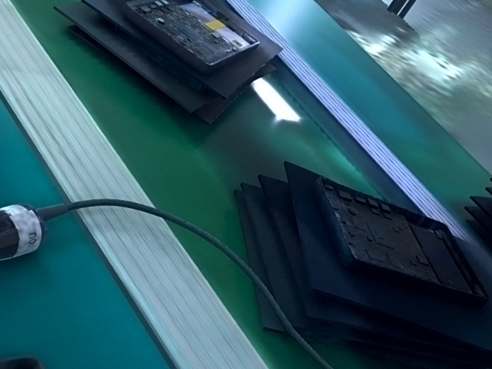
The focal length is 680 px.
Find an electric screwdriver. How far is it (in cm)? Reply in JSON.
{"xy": [25, 225], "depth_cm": 49.4}
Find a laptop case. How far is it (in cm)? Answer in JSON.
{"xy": [368, 251], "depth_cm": 72.7}
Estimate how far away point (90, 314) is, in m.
0.513
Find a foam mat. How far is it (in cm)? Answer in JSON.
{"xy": [453, 319], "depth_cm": 74.6}
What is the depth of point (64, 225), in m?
0.570
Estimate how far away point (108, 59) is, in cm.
88.7
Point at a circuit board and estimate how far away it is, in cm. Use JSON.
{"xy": [196, 31], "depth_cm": 98.1}
